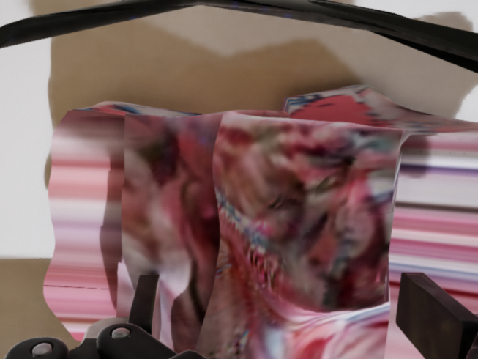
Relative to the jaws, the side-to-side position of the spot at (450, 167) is 0.069 m right.
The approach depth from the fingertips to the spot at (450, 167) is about 0.010 m.
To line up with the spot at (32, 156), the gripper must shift left.
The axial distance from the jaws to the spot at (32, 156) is 0.117 m.
